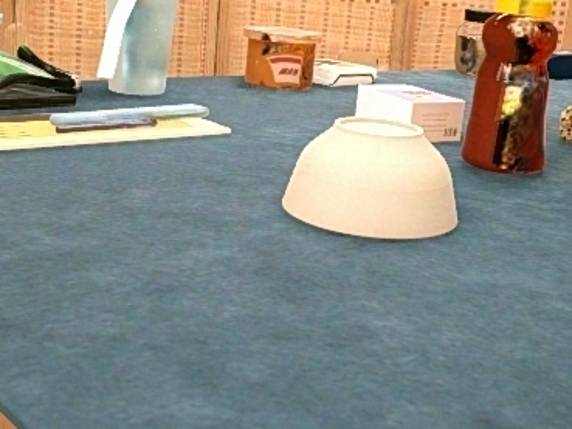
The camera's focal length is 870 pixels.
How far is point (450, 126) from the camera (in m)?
0.801
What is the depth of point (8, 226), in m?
0.476
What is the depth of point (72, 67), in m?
1.230
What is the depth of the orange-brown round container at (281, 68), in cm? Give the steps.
Actual size ≈ 7.8 cm
Edges: (246, 62), (312, 68)
Apparent size = √((312 − 246)² + (68 − 62)²) = 66 px
Depth = focal length × actual size ÷ apparent size = 870 × 7.8 ÷ 66 = 102.8 cm
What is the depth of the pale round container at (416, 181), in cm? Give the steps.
Actual size ≈ 9.9 cm
Edges: (289, 178), (450, 178)
Apparent size = 450 − 289 = 161 px
Depth = focal length × actual size ÷ apparent size = 870 × 9.9 ÷ 161 = 53.5 cm
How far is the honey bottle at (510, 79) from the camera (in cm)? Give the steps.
Actual size ≈ 12.4 cm
Edges: (500, 173), (518, 15)
Apparent size = √((518 − 500)² + (173 − 15)²) = 159 px
Depth = focal length × actual size ÷ apparent size = 870 × 12.4 ÷ 159 = 67.8 cm
